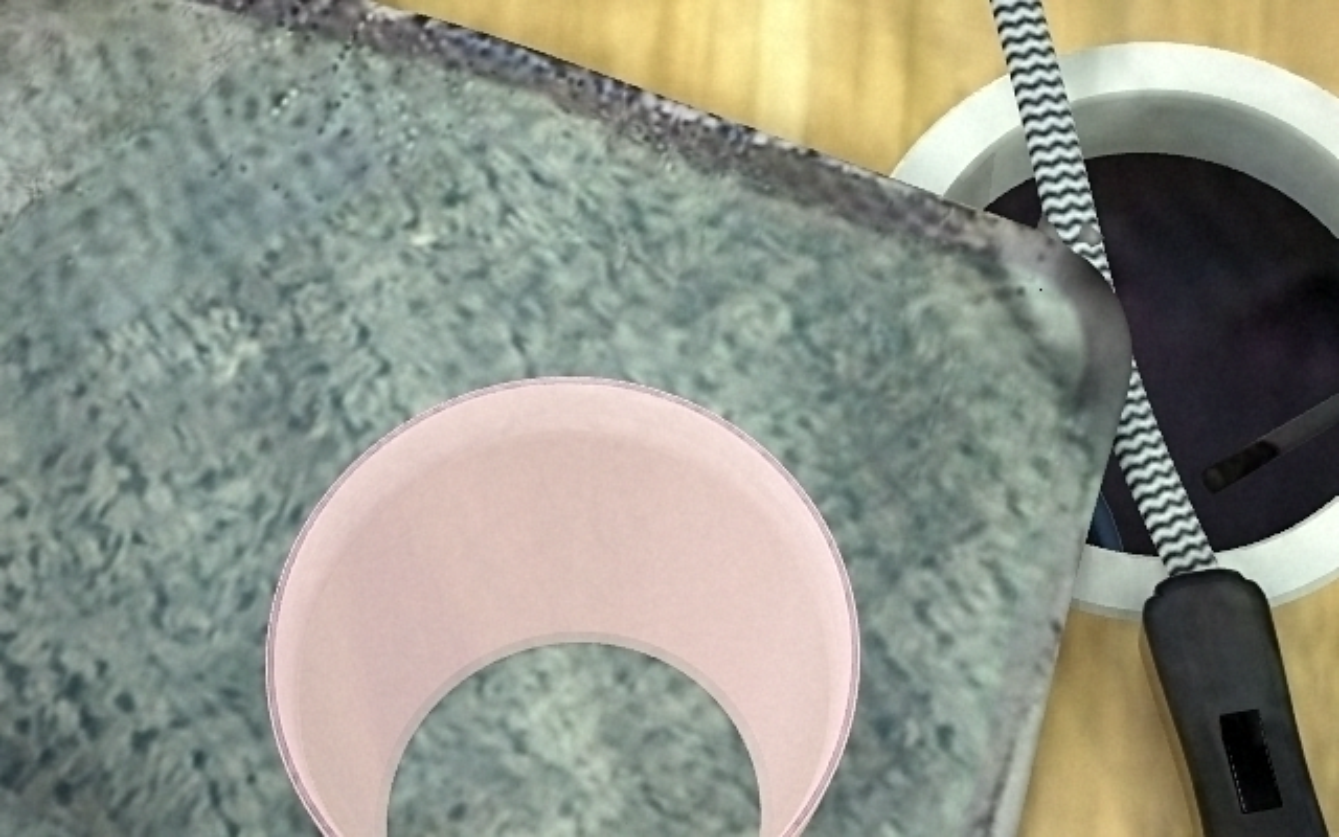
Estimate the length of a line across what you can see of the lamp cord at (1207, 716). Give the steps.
True span ≈ 1.9 cm
Opposite edges: (1163, 728), (1290, 695)
Span in the image = √((1290 − 1163)² + (728 − 695)²) = 131 px
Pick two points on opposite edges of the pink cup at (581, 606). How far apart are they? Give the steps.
True span ≈ 7.5 cm
Opposite edges: (271, 606), (855, 606)
Span in the image = 855 − 271 = 584 px
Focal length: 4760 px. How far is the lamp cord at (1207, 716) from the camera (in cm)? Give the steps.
Depth = focal length × true span / span in the image = 4760 × 1.9 / 131 = 69.0 cm
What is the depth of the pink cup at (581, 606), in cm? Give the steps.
Depth = focal length × true span / span in the image = 4760 × 7.5 / 584 = 61.1 cm
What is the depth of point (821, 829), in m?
0.670
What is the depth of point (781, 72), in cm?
73.1
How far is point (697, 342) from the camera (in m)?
0.702
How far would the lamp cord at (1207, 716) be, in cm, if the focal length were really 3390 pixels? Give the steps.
Depth = focal length × true span / span in the image = 3390 × 1.9 / 131 = 49.2 cm
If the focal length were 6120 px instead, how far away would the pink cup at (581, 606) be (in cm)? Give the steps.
Depth = focal length × true span / span in the image = 6120 × 7.5 / 584 = 78.6 cm
